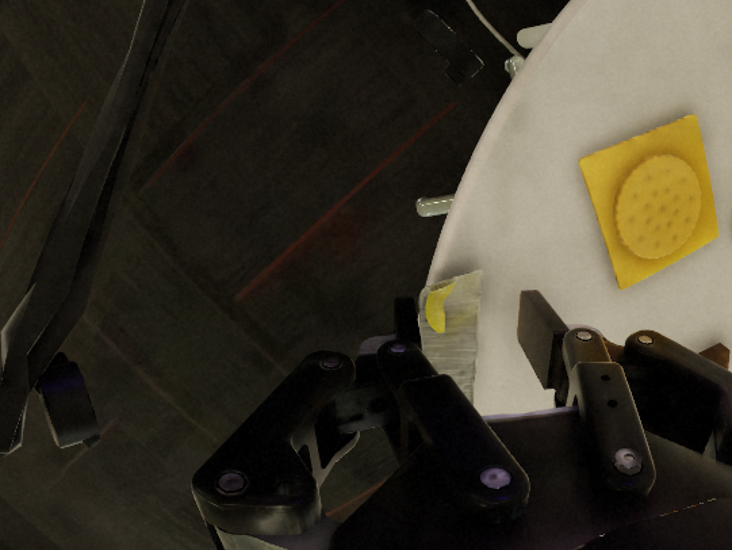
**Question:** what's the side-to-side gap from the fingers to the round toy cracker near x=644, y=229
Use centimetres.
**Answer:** Right by 8.2 cm

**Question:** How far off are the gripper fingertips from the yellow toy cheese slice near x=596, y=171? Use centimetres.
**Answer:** 7.9 cm

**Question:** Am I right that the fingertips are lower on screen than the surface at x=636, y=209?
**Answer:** Yes

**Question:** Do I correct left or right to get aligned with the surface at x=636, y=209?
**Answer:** Right

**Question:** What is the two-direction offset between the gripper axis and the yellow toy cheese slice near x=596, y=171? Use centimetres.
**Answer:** Right by 5.6 cm and up by 5.3 cm

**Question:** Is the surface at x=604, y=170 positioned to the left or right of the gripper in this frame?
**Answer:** Right

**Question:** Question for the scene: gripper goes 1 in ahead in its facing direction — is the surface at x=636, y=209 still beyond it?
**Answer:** No

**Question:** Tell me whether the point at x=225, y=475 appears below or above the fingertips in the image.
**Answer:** Below

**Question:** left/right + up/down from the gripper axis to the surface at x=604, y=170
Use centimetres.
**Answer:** Right by 6.0 cm and up by 5.4 cm

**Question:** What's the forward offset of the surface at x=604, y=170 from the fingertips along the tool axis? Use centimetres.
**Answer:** 1.8 cm

